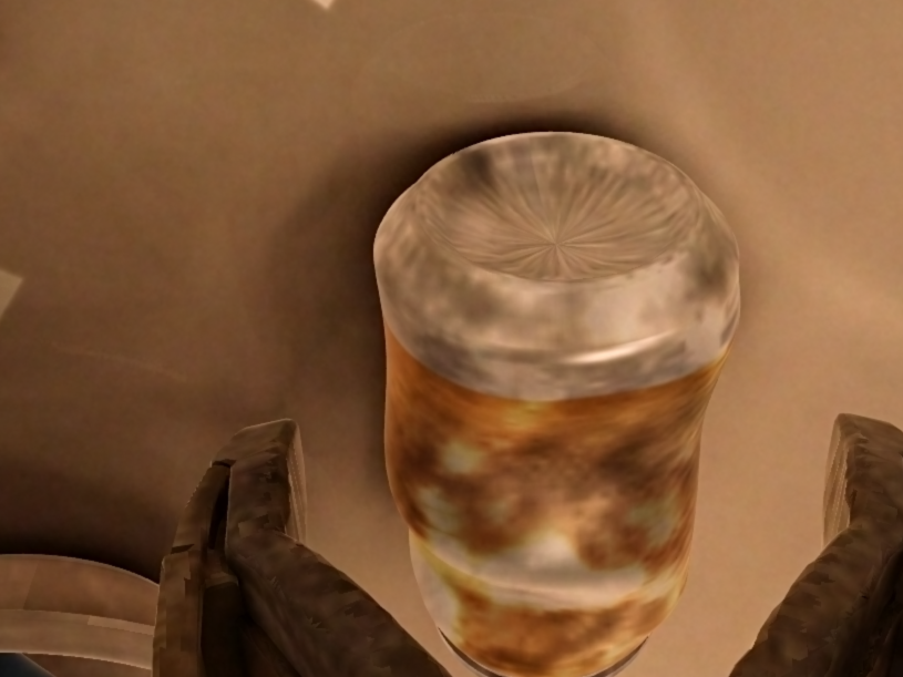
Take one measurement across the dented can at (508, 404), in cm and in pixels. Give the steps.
Real size ~ 5.6 cm
Opposite edges: (385, 404), (707, 404)
Apparent size = 707 - 385 = 322 px
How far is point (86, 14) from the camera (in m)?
0.13
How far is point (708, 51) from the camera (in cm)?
15.9
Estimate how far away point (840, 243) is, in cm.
19.8
